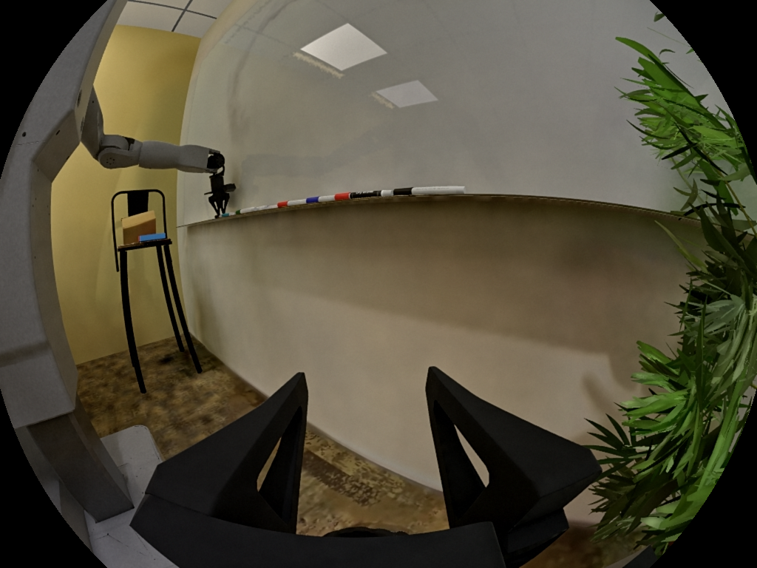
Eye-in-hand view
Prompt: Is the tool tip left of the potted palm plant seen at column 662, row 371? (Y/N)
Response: Y

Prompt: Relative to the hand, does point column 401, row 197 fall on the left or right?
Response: Confirmed: right.

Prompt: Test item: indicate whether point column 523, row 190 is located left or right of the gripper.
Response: Right, I think.

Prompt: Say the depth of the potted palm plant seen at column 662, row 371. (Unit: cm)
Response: Around 17.9 cm.

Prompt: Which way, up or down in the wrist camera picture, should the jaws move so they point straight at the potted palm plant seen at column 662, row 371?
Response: The gripper should go down.

